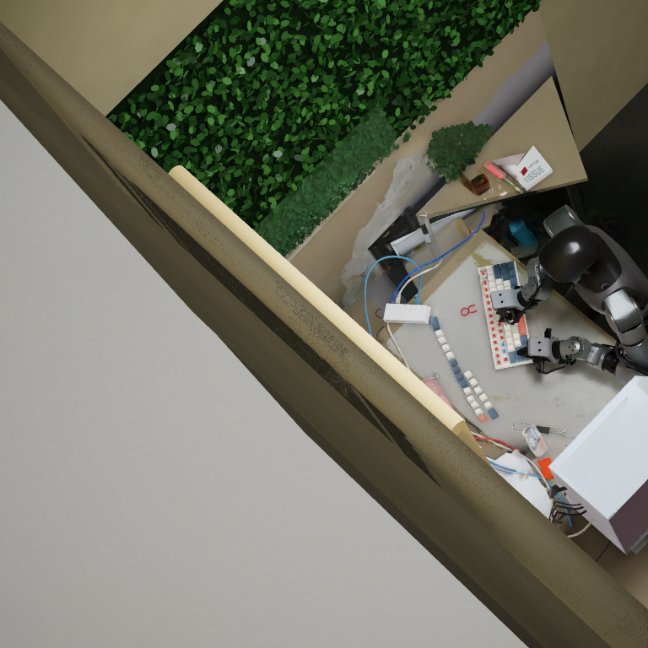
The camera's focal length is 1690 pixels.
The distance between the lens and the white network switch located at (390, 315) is 4.57 meters.
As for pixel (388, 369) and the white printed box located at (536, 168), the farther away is the white printed box located at (536, 168).
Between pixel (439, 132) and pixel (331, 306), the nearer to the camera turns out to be pixel (331, 306).
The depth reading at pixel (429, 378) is 4.49 meters.
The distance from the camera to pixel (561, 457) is 3.92 meters.
